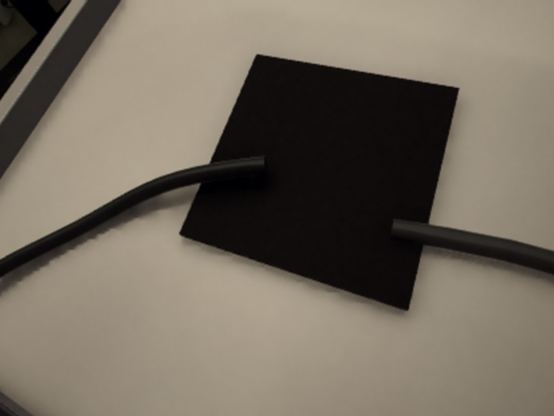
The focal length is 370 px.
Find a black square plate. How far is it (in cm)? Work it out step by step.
Pixel: (311, 128)
Opposite edges: (215, 149), (432, 199)
Apparent size = sqrt((432 - 215)^2 + (199 - 149)^2) = 223 px
Real size: about 7.3 cm
Distance from the camera = focal length * real size / apparent size = 370 * 7.3 / 223 = 12.1 cm
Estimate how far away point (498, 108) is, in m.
0.118
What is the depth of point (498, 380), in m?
0.096
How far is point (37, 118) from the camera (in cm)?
15.7
